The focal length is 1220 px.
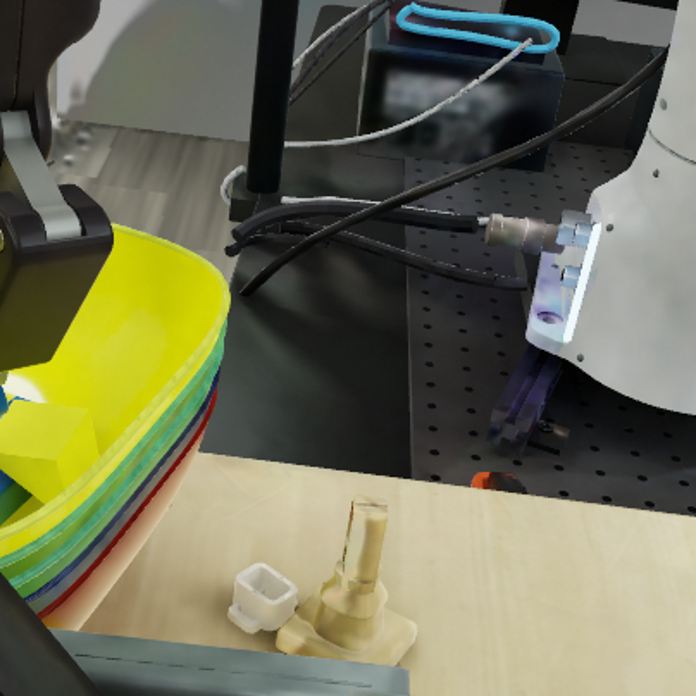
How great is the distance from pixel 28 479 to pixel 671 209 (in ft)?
1.419

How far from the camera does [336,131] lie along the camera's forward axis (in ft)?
3.847

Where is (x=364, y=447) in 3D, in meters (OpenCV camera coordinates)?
(0.010, 0.060, 0.743)

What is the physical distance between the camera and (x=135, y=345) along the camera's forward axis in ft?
1.514

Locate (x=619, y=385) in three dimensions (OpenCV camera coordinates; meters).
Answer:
(0.162, 0.023, 0.746)

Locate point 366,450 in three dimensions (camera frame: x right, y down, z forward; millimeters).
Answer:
(11, 62, 740)

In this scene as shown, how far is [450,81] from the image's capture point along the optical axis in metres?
1.095

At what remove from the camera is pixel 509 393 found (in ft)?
2.445

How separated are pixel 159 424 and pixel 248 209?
66.8 centimetres

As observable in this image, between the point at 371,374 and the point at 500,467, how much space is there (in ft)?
0.414

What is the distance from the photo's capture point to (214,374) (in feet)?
1.366

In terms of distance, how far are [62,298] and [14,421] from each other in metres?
0.130

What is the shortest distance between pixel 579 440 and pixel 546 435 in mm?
30

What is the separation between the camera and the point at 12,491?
412mm

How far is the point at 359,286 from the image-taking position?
0.917 metres

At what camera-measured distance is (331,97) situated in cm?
124.9

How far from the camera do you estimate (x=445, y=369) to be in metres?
0.817

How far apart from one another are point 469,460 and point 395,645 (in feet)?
0.969
